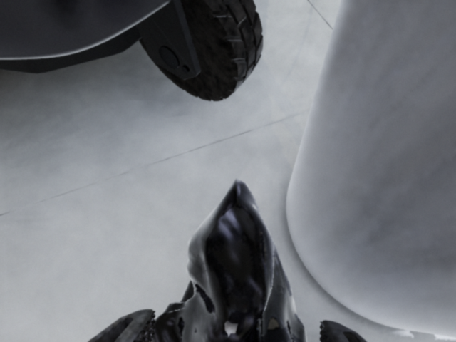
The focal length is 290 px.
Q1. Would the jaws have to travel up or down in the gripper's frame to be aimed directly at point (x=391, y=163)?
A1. up

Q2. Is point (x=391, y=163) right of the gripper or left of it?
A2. right

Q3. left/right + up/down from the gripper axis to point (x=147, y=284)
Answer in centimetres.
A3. left 8; down 6

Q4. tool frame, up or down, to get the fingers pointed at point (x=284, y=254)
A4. down

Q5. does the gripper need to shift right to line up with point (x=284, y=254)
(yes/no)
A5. yes

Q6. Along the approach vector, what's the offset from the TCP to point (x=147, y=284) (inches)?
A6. 6

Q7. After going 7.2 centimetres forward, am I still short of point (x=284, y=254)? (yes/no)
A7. yes

